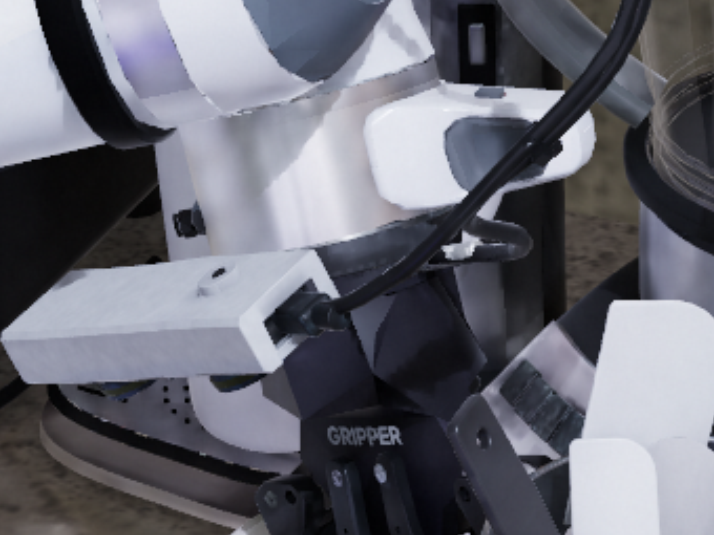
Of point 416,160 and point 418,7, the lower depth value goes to point 416,160.
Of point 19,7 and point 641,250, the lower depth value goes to point 19,7.
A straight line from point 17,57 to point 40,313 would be 13 cm long.
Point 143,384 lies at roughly 145 cm from the camera.
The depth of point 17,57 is 135 cm.
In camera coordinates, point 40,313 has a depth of 146 cm.
